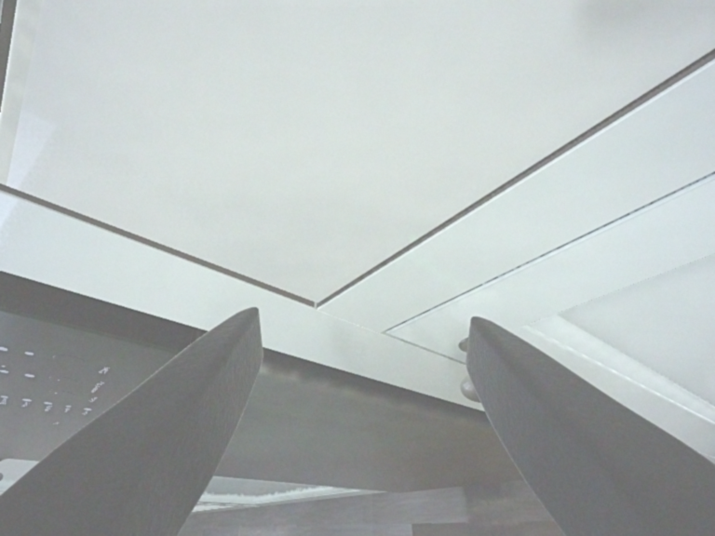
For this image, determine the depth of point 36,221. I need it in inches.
approximately 5.7 in
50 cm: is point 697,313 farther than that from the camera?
no
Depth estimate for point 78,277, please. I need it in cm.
approximately 17.4 cm
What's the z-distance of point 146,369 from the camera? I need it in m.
approximately 0.246 m
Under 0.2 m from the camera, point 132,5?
yes
